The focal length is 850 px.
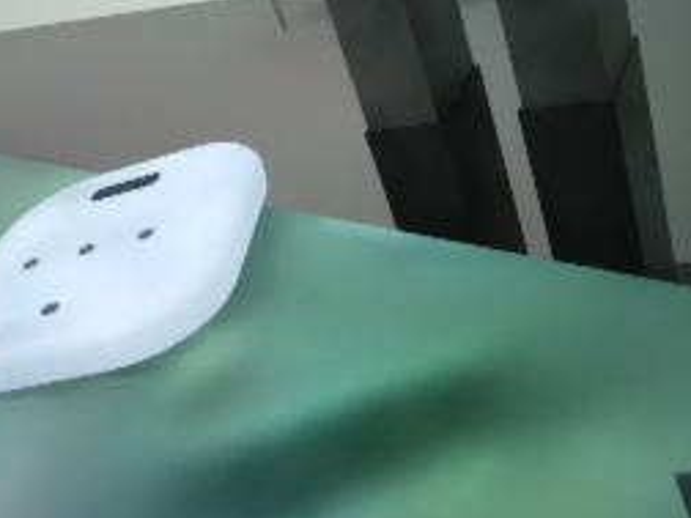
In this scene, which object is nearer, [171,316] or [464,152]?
[171,316]

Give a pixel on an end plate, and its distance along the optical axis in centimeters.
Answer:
(111,248), 8.1 centimeters

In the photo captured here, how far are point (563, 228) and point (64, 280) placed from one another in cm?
47.0

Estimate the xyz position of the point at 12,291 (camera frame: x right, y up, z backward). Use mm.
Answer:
(-33, -3, -80)

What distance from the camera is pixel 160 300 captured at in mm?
69

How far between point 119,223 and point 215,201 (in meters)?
0.011

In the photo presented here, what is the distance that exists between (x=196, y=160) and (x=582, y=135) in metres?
0.419

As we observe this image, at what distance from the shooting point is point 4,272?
8.4cm

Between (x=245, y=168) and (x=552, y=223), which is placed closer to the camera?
(x=245, y=168)

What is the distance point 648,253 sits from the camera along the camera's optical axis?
528 mm

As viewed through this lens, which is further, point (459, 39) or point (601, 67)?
point (459, 39)

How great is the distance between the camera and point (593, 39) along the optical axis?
1.484 feet

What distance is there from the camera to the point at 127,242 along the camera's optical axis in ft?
0.264

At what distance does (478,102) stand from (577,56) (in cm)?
10.9

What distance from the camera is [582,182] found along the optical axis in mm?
500

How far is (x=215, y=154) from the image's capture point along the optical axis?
3.64 inches

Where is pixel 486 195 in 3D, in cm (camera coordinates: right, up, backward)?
(8.9, 4.1, -57.1)

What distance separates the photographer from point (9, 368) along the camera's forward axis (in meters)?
0.071
